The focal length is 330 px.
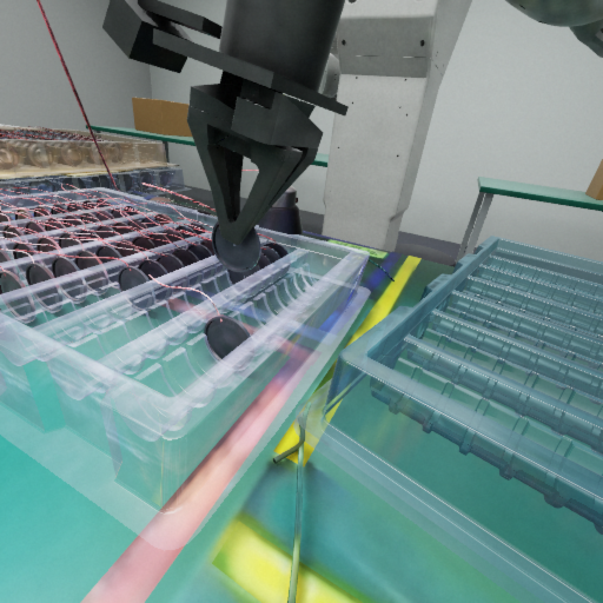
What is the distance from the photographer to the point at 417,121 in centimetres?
66.1

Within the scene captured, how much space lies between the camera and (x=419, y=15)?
0.551m

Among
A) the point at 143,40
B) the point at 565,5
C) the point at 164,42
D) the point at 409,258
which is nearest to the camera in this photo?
the point at 164,42

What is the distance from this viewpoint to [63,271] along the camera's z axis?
281 mm

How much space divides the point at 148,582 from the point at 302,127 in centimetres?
21.9

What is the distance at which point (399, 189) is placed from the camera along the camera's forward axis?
0.720 metres

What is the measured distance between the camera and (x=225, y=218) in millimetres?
220

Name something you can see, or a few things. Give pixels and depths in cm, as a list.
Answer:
- black round speaker [246, 257]: 23.3 cm

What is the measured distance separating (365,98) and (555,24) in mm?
434

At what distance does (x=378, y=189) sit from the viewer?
0.739 meters

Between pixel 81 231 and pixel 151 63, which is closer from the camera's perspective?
pixel 151 63

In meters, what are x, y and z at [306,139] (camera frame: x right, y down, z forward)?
(0.003, -0.094, 0.192)

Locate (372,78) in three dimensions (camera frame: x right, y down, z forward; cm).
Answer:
(14.4, -45.2, 66.6)

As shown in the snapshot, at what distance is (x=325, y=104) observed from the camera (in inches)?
7.40

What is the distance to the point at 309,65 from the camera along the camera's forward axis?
165mm

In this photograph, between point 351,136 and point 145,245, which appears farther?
point 351,136

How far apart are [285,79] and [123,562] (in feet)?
0.684

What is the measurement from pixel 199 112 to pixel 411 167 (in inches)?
26.17
